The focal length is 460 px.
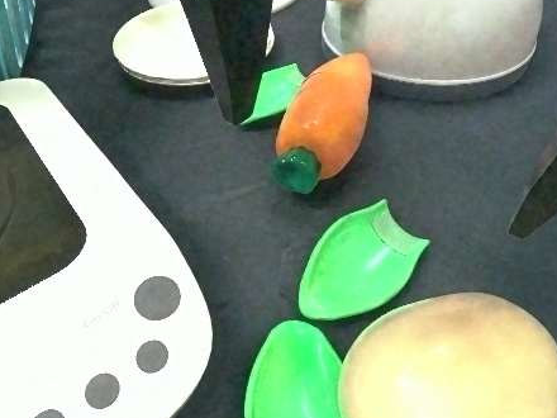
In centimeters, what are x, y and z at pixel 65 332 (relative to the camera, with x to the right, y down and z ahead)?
(-5.9, 3.4, 12.9)

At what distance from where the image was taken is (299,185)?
185mm

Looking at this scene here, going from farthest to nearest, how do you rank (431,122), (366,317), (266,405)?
(431,122), (366,317), (266,405)

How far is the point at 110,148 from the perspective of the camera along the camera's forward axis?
9.13 inches

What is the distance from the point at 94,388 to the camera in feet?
0.407

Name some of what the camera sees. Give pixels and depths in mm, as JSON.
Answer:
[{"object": "husk leaf", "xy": [372, 243], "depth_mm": 180}, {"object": "toy carrot", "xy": [339, 113], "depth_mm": 190}]

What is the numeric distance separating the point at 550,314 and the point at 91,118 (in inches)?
9.17

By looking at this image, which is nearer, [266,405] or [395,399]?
[395,399]

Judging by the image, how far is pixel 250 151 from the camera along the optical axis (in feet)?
0.742

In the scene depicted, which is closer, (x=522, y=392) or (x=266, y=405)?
(x=522, y=392)

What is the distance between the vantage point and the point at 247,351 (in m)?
0.158

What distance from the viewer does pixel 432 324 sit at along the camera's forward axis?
4.54 inches

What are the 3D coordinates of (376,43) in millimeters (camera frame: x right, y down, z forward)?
(52, -87, 237)

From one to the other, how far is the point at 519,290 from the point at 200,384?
0.385 ft

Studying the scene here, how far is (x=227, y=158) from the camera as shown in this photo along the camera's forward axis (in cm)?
22.3

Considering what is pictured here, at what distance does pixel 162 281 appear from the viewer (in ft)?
0.458

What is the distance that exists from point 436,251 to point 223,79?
0.351 ft

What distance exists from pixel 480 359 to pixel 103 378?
0.096 metres
